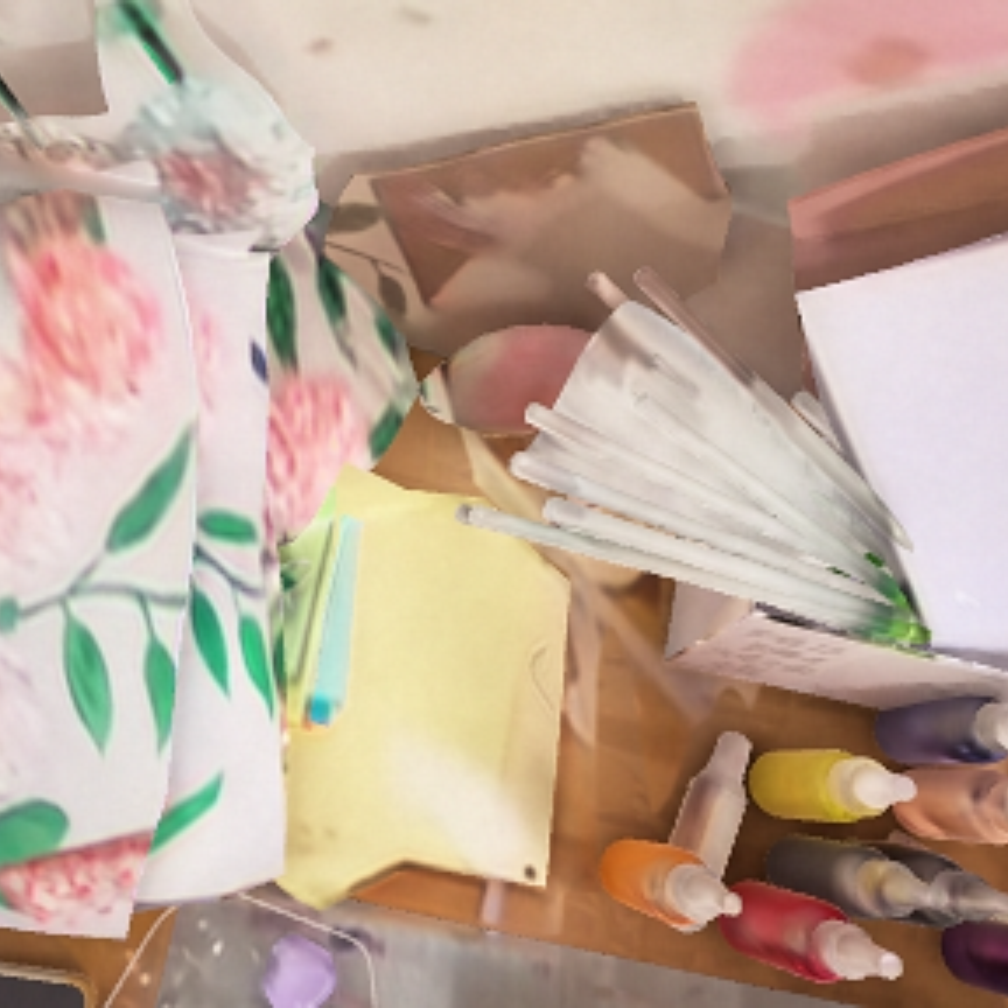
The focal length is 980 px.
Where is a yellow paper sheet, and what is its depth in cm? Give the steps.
Position in the image: (477, 806)
Edge pixels: (411, 871), (446, 494)
Size in the image = sqrt((446 - 411)^2 + (871 - 494)^2) = 379 px
True size ≈ 18.4 cm
Depth = focal length * true size / size in the image = 980 * 18.4 / 379 = 47.6 cm
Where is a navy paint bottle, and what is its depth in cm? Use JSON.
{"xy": [957, 736], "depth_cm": 44.8}
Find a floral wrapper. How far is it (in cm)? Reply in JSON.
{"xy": [169, 131], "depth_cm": 39.3}
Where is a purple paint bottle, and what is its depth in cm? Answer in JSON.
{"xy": [988, 967], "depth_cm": 45.1}
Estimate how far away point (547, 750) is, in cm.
48.1
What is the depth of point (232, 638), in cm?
44.4
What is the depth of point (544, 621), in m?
0.497
